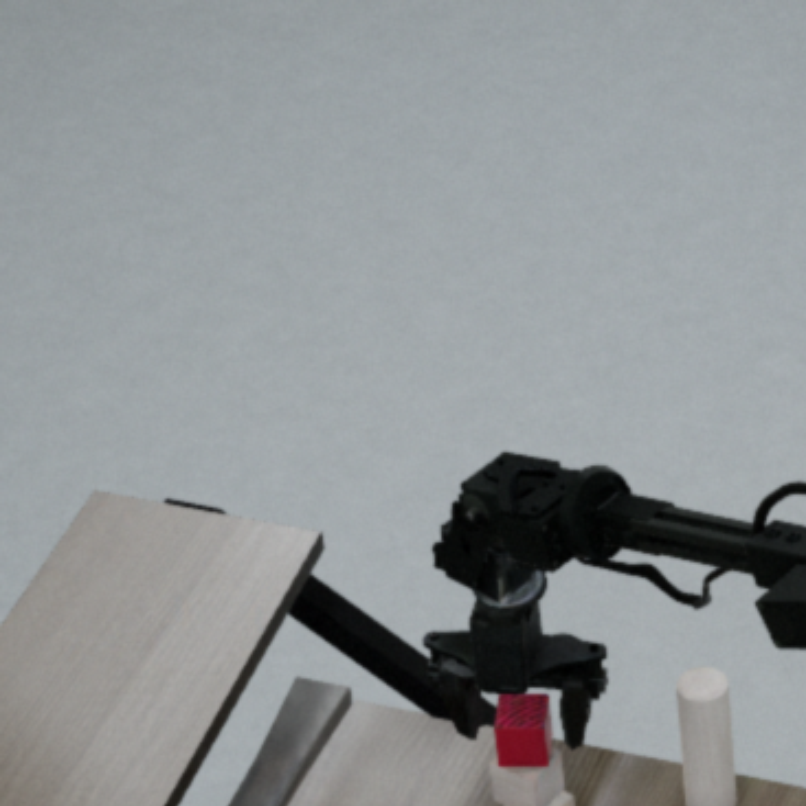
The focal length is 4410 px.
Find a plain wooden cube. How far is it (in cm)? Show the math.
Position in the image: (506, 787)
Opposite edges: (492, 787), (564, 779)
Apparent size = √((564 − 492)² + (787 − 779)²) = 72 px
Physical size ≈ 4.1 cm
Depth = focal length × physical size / apparent size = 4410 × 4.1 / 72 = 251.1 cm
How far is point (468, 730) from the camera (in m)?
2.478
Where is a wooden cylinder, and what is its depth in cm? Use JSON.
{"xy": [708, 767], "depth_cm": 250.6}
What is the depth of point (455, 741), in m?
2.597
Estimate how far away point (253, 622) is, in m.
2.486
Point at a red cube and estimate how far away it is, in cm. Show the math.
Position in the image: (523, 732)
Opposite edges: (494, 730), (551, 730)
Apparent size = 551 − 494 = 57 px
Physical size ≈ 3.2 cm
Depth = focal length × physical size / apparent size = 4410 × 3.2 / 57 = 247.6 cm
